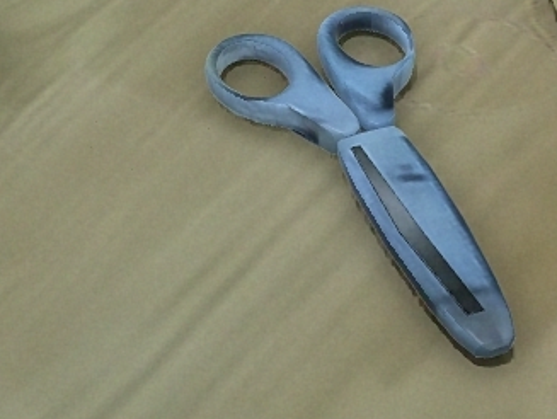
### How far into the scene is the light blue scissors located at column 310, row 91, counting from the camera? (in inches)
9.2in

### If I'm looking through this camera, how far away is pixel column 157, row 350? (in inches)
7.2in

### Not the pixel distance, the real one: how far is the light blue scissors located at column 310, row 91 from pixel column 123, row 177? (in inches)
2.3in

